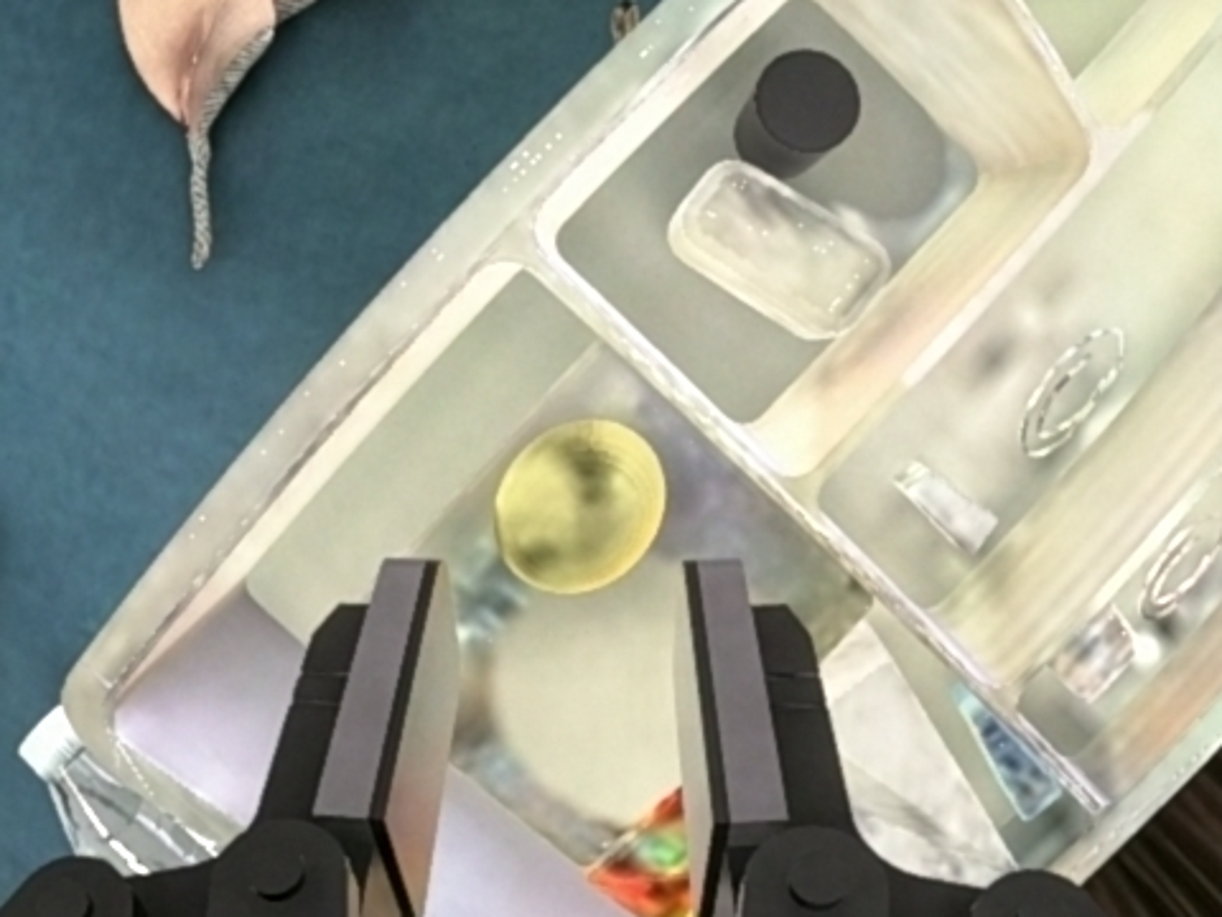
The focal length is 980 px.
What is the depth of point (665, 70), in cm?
10.0
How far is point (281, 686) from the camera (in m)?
0.152
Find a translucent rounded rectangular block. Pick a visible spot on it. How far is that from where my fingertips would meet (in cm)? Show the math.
Where the fingertips would meet: pixel (562, 655), depth ≈ 11.1 cm
Translucent rounded rectangular block: pixel (838, 286), depth ≈ 13.6 cm
Forward = object depth − fingertip depth = 13.6 − 11.1 = 2.5 cm
Right of the fingertips ≈ 3.8 cm
Down from the fingertips ≈ -4.7 cm
Straight-line distance = √(forward² + right² + down²) = √(2.5² + 3.8² + (-4.7)²) = 6.5 cm
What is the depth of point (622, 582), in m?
0.145
